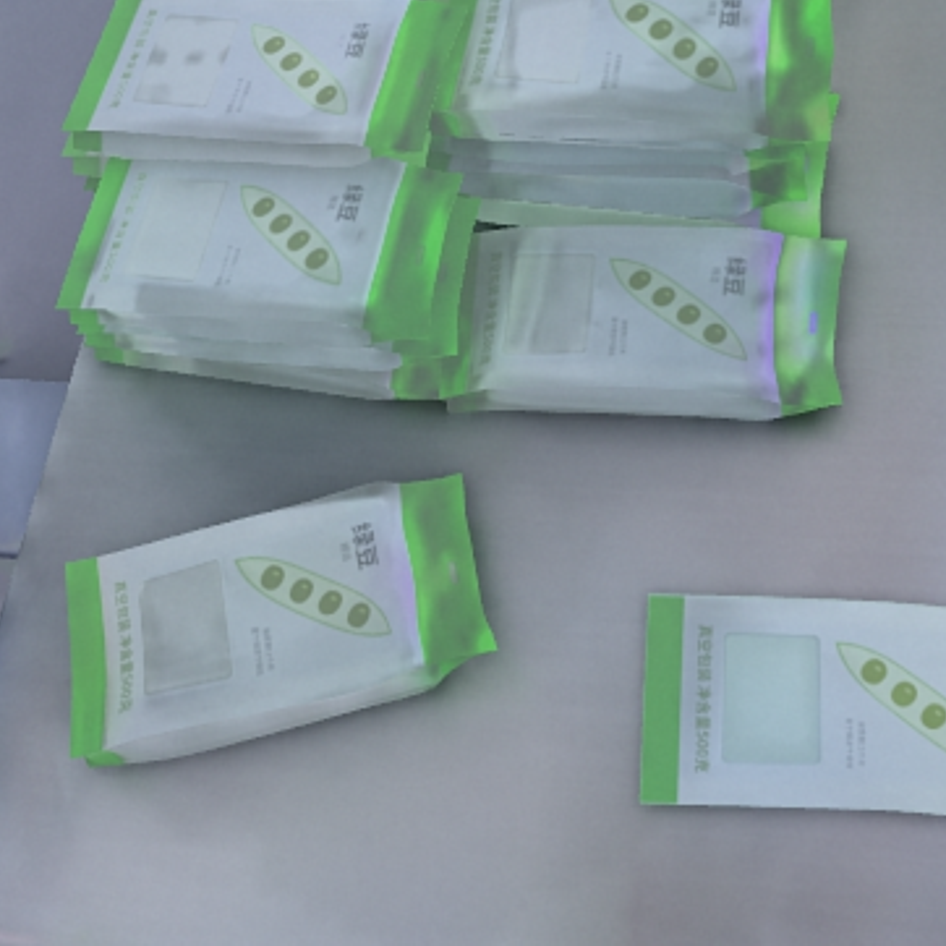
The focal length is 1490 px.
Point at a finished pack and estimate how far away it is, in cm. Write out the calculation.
Location: (638, 341)
Edges: (640, 415), (645, 225)
Size in the image = √((645 − 640)² + (415 − 225)²) = 190 px
Actual size ≈ 14.0 cm
Distance from the camera = focal length × actual size / size in the image = 1490 × 14.0 / 190 = 109.8 cm
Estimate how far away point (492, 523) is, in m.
0.997
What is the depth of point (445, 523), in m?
0.977
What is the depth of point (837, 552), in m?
0.949
